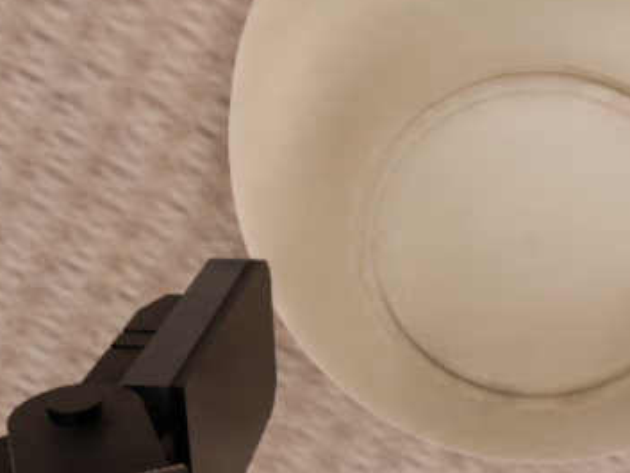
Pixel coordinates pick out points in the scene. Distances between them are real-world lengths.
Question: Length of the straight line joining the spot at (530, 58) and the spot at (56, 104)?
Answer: about 10.9 centimetres

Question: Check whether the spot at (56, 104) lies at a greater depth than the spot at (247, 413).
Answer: yep

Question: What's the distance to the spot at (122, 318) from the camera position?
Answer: about 25.0 centimetres

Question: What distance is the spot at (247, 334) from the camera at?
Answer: about 14.3 centimetres

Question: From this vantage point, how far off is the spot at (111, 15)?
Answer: about 22.7 centimetres

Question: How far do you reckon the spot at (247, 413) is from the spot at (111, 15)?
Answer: about 10.7 centimetres

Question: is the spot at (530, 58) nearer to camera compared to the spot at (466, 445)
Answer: yep

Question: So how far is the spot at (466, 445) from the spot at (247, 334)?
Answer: about 6.0 centimetres

